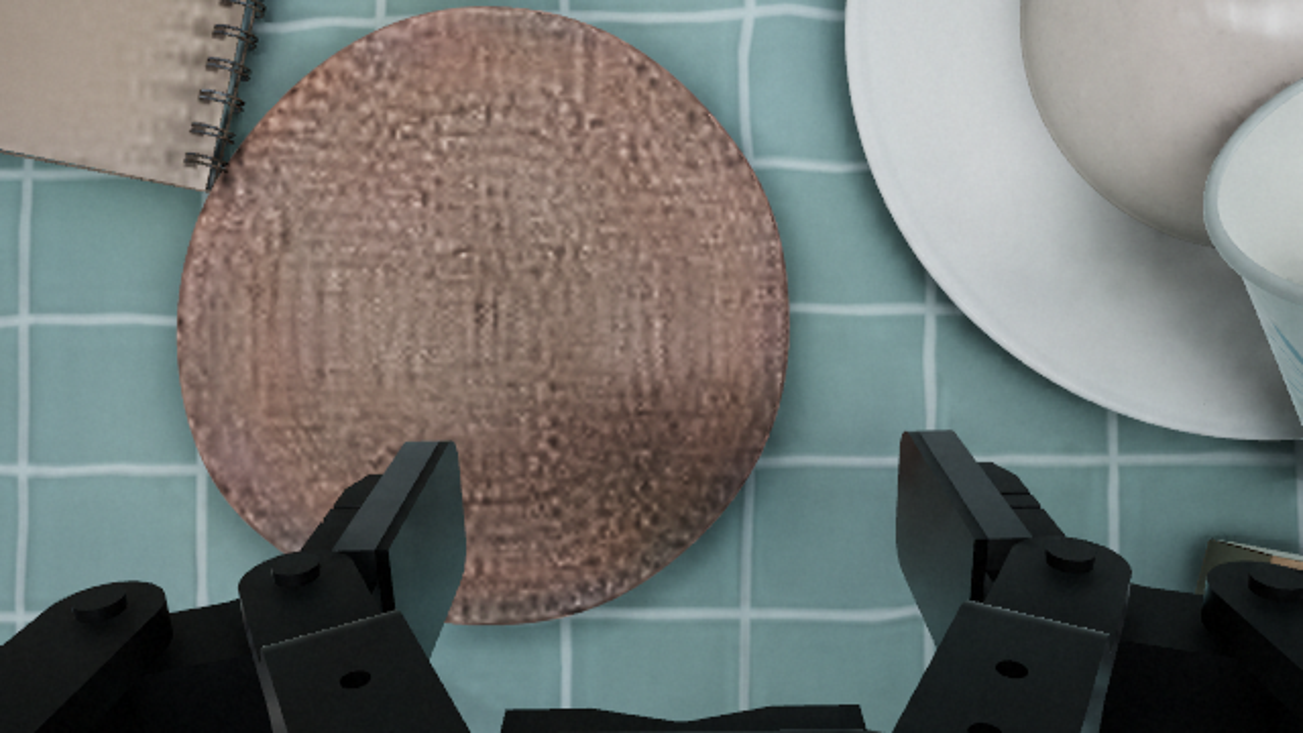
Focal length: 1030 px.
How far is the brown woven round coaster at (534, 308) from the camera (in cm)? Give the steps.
Real size ≈ 15.6 cm
Opposite edges: (211, 191), (769, 431)
Size in pixels = √((769 - 211)² + (431 - 191)²) = 607 px
Depth = focal length · real size / size in pixels = 1030 · 15.6 / 607 = 26.5 cm
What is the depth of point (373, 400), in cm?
26.0
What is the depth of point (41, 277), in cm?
27.0
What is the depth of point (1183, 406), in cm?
25.0
